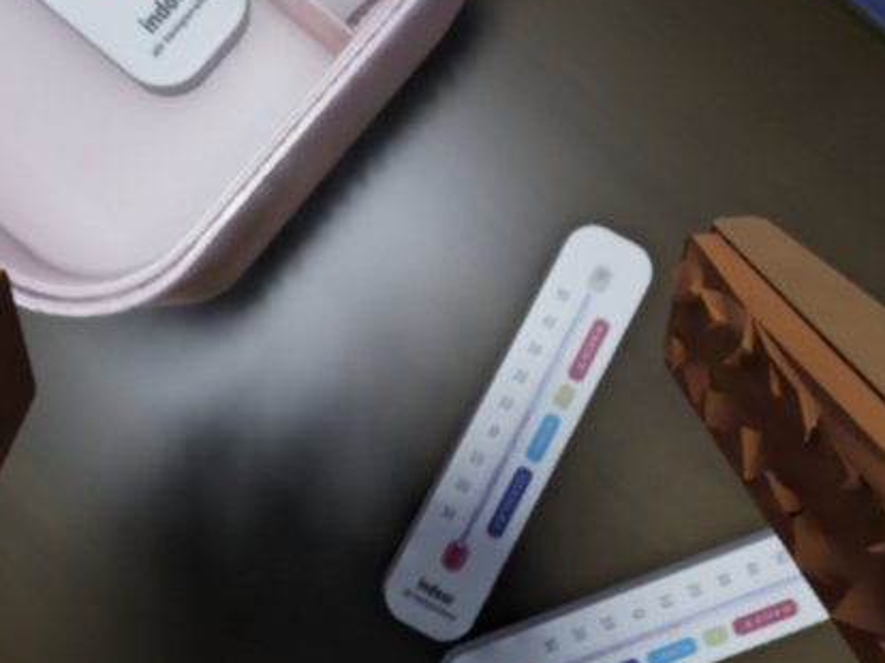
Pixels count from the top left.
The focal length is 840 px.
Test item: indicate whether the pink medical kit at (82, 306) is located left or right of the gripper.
That's left.
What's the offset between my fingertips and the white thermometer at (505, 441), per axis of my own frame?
Estimate: 6.0 centimeters right, 14.2 centimeters down and 15.4 centimeters forward.
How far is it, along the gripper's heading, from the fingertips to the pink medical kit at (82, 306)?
Approx. 7.1 centimeters.
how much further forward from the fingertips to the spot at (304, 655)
Approximately 12.4 centimeters.
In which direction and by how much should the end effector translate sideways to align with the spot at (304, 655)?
Roughly 0.5 centimeters left for the spot at (304, 655).
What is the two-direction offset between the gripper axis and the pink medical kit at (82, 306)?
The in-plane displacement from the gripper axis to the pink medical kit at (82, 306) amounts to 4.3 centimeters left and 4.1 centimeters down.
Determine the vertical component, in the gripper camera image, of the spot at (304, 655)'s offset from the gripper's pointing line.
That's 20.6 centimeters down, gripper frame.
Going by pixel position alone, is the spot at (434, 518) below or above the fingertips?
The spot at (434, 518) appears below the fingertips in the picture.
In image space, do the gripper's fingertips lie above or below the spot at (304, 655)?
The gripper's fingertips appear above the spot at (304, 655) in the 2D image.
